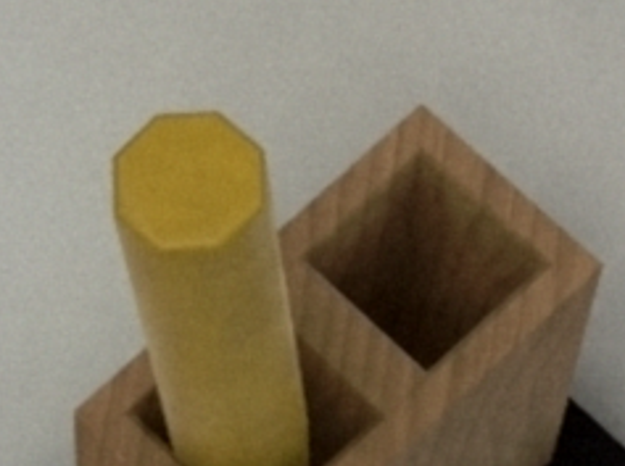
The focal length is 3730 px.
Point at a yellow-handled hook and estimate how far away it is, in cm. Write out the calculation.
Position in the image: (214, 369)
Edge pixels: (143, 331), (289, 308)
Span in the image = sqrt((289 - 143)^2 + (331 - 308)^2) = 148 px
Physical span ≈ 1.7 cm
Distance = focal length * physical span / span in the image = 3730 * 1.7 / 148 = 42.8 cm
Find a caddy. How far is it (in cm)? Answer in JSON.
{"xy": [452, 404], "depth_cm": 46.0}
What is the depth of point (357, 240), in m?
0.479
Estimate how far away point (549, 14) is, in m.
0.564
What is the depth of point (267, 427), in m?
0.439
